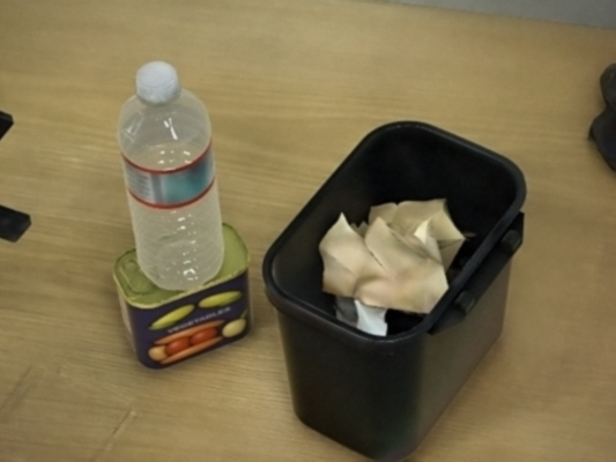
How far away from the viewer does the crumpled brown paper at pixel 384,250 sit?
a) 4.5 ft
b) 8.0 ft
a) 4.5 ft
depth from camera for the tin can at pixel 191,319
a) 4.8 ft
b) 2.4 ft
a) 4.8 ft
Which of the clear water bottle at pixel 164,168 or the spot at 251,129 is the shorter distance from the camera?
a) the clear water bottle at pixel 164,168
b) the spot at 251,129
a) the clear water bottle at pixel 164,168
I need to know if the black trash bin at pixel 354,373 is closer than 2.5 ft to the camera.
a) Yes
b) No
b) No
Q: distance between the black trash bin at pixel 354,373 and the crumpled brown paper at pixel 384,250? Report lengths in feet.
0.3 ft
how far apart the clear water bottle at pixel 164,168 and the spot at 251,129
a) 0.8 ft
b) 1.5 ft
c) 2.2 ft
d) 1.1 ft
d) 1.1 ft
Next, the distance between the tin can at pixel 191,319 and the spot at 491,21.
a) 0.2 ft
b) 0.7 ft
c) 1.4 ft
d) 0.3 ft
c) 1.4 ft
